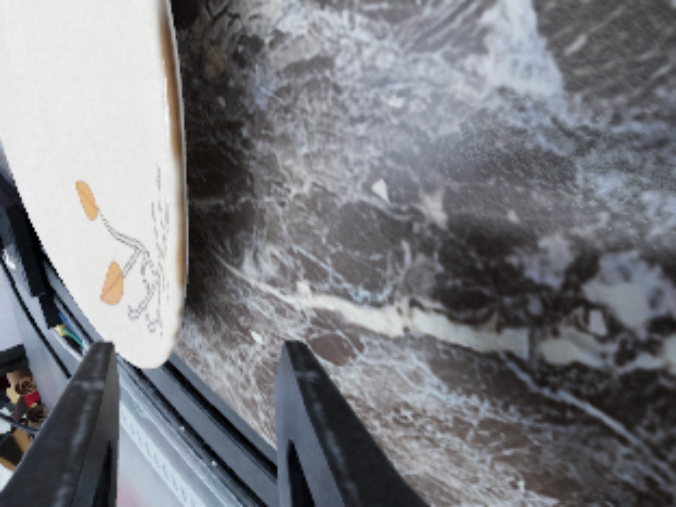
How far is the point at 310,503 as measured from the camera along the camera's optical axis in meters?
0.083

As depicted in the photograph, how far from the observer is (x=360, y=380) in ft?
0.414

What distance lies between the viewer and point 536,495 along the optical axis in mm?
98

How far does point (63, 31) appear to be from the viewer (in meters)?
0.164

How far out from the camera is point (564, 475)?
91 millimetres

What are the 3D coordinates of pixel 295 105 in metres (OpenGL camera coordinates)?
(-0.008, 0.027, -0.107)

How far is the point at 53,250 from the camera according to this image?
0.227m

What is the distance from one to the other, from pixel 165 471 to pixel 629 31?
0.307 m

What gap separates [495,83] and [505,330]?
1.48 inches

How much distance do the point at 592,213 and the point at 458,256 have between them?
2.5 cm

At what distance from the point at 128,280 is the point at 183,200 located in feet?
0.276

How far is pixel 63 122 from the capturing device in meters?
0.196

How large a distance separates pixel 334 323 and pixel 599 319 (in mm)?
61

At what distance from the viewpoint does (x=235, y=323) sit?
16.3 centimetres

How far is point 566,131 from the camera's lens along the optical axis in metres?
0.070

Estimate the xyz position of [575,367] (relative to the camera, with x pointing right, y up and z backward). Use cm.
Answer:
(3.5, -1.8, -8.3)

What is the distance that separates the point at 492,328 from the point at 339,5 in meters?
0.057

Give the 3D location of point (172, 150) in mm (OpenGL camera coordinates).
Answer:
(-30, 19, -104)
